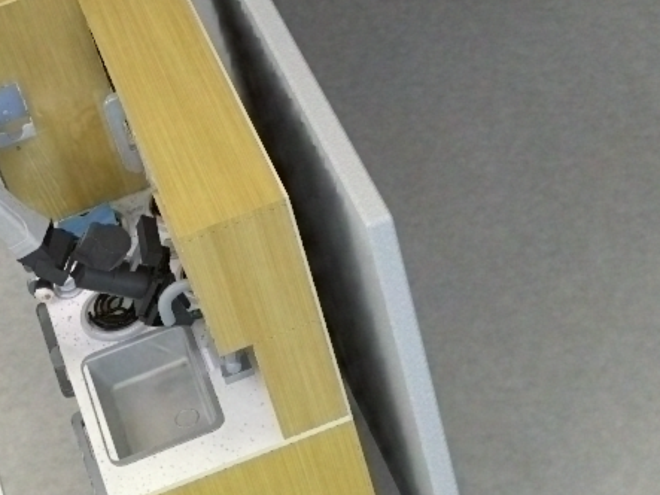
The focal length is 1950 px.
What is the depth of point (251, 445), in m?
2.970
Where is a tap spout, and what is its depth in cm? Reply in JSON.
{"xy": [164, 303], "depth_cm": 297.1}
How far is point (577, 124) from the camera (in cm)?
425.7
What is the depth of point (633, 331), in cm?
380.2
